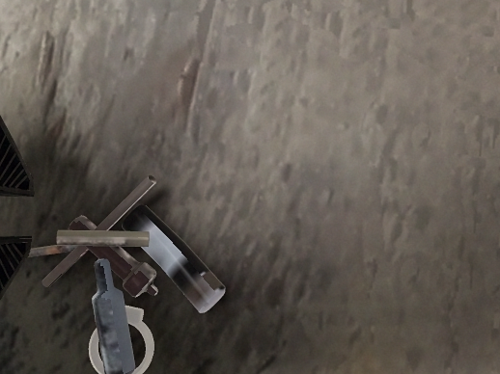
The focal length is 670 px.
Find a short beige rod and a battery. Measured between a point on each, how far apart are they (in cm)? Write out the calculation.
Short beige rod: pixel (122, 235), depth ≈ 21.3 cm
Battery: pixel (185, 265), depth ≈ 21.5 cm
Difference in the image plane ≈ 2.2 cm
Depth difference = 21.5 - 21.3 = 0.2 cm
Straight-line distance = √(difference in the image plane² + depth difference²) = √(2.2² + 0.2²) = 2.2 cm
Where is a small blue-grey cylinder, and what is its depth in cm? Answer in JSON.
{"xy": [118, 359], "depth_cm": 21.0}
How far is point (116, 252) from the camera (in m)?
0.218
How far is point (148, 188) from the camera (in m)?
0.213
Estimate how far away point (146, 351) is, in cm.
21.8
